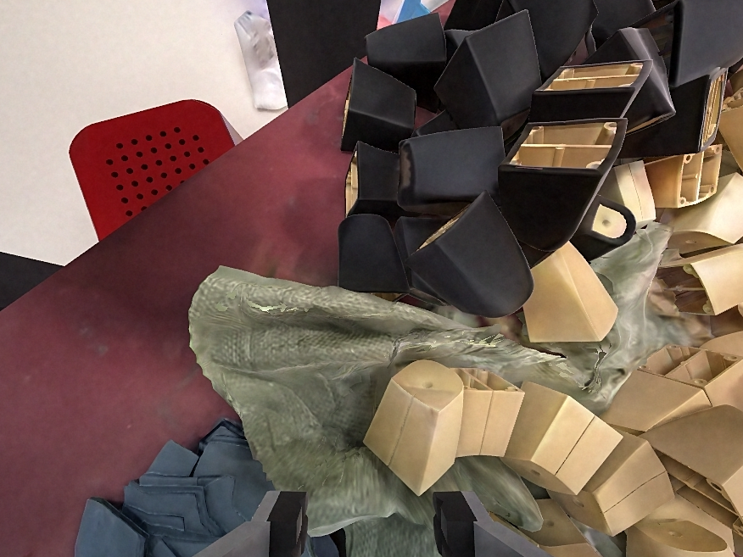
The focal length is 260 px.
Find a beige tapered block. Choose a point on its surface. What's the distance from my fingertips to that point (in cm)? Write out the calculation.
Where the fingertips would meet: pixel (370, 508), depth ~ 9.9 cm
Beige tapered block: pixel (426, 410), depth ~ 18.2 cm
Ahead = object depth - fingertip depth = 18.2 - 9.9 = 8.3 cm
Right of the fingertips ~ 4.0 cm
Down from the fingertips ~ 0.2 cm
Total distance = sqrt(ahead**2 + right**2 + down**2) = sqrt(8.3**2 + 4.0**2 + 0.2**2) = 9.2 cm
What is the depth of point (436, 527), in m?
0.093
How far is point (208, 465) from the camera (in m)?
0.205
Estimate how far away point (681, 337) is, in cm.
29.3
